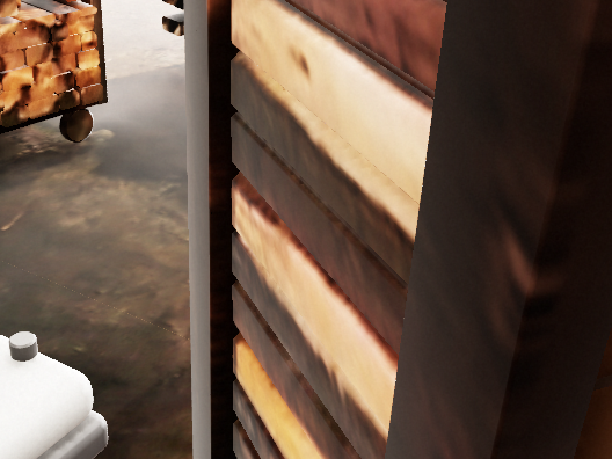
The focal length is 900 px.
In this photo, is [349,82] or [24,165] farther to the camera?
[24,165]

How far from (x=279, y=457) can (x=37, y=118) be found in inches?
73.10

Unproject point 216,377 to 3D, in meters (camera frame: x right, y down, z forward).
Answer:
(-0.073, 0.121, 0.730)

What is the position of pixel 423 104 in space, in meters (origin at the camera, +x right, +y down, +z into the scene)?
(0.052, -0.055, 0.401)

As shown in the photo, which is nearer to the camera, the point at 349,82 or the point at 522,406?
the point at 522,406

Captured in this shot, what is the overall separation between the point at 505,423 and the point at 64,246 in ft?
6.038

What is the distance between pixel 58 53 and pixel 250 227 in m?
1.771

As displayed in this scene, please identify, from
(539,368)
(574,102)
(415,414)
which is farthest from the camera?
(415,414)

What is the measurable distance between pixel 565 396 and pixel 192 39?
16.67 inches

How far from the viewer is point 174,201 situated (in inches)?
87.94

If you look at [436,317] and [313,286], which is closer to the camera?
[436,317]

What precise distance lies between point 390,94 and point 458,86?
0.152m

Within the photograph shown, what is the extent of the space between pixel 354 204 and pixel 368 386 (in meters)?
0.102

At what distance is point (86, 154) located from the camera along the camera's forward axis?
2.425m

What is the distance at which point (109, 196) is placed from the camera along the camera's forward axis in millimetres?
2242

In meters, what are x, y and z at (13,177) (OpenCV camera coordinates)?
(-0.753, -0.133, 2.298)

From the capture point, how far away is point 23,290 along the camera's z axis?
184.4 centimetres

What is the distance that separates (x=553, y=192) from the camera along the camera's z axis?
9.33 inches

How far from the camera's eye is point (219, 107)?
620mm

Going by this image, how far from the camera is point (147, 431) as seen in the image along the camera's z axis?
4.880 feet

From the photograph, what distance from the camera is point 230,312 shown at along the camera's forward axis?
2.313ft

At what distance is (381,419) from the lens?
1.580ft

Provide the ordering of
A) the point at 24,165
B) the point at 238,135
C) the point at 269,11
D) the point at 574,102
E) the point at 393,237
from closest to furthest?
the point at 574,102 → the point at 393,237 → the point at 269,11 → the point at 238,135 → the point at 24,165
